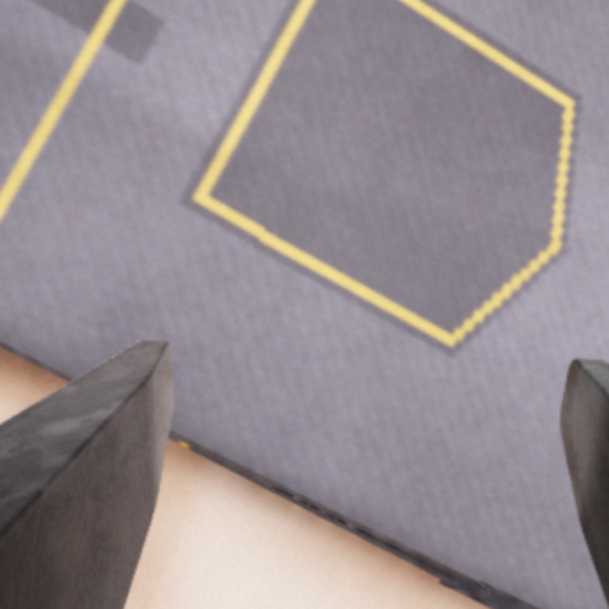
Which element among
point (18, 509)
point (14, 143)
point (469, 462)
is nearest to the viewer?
point (18, 509)

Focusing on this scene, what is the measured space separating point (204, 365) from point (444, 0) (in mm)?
94

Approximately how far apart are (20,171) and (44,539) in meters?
0.116

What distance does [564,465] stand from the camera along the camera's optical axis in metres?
0.199

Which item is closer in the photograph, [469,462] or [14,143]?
[14,143]

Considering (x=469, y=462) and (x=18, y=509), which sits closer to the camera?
(x=18, y=509)

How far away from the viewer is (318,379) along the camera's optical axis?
186mm

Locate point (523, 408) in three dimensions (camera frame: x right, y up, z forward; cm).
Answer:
(4.9, -2.3, 19.7)

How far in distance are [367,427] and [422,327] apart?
2.5 cm

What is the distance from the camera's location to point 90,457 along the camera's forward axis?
8.0cm

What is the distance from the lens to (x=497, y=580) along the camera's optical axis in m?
0.195

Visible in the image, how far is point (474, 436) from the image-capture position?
7.65 inches

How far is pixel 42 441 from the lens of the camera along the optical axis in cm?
7.9

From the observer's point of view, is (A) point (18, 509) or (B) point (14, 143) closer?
(A) point (18, 509)

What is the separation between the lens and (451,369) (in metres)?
0.193

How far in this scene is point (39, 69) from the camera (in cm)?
17.3

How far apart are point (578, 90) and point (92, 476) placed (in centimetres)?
15.7

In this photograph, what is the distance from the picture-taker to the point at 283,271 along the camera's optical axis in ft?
0.605

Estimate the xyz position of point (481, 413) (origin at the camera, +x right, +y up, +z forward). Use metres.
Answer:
(0.039, -0.024, 0.195)

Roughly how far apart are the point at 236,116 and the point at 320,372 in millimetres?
56

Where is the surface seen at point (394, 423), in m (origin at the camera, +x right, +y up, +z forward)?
(0.019, -0.026, 0.190)

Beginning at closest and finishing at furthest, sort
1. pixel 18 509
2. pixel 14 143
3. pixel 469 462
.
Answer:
pixel 18 509 < pixel 14 143 < pixel 469 462

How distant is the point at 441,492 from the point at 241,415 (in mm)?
48
